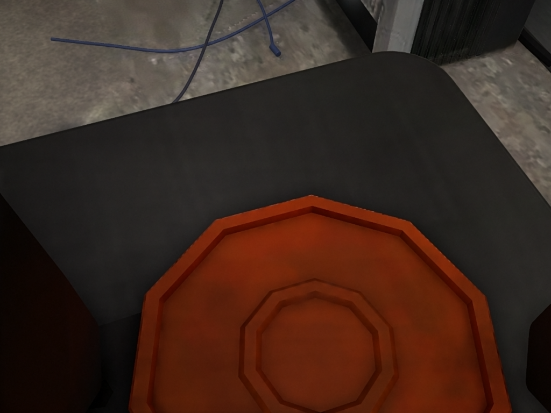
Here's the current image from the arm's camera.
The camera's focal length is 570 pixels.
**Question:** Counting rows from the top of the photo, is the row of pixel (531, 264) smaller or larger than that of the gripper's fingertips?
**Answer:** Smaller.

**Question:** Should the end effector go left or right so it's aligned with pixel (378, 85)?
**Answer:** Right.

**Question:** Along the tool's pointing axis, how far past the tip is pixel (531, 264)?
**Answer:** About 3 cm.

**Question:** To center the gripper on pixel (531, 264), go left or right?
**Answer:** Right.

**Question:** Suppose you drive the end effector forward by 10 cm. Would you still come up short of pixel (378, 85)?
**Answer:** Nope.

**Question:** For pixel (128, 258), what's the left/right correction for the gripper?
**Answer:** Left: 4 cm.

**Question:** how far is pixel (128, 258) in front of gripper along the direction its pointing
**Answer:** About 3 cm.

